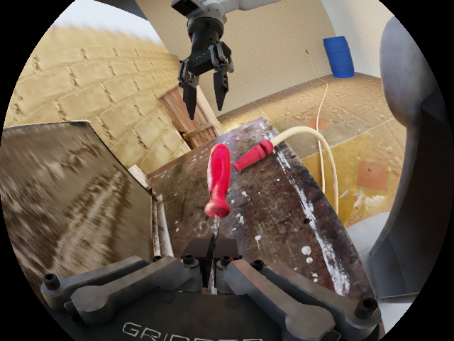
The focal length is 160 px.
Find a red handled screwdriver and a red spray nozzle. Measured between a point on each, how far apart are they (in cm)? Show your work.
Red handled screwdriver: at (220, 179), depth ≈ 14.8 cm
Red spray nozzle: at (267, 146), depth ≈ 32.9 cm
Offset across the image ≈ 11.0 cm
Depth offset = 32.9 − 14.8 = 18.1 cm
Straight-line distance = √(offset across the image² + depth offset²) = √(11.0² + 18.1²) = 21.2 cm
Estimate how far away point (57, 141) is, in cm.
13.8
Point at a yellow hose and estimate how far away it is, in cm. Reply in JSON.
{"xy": [291, 132], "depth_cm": 34.1}
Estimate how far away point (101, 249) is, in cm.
12.4
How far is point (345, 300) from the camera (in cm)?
2.1
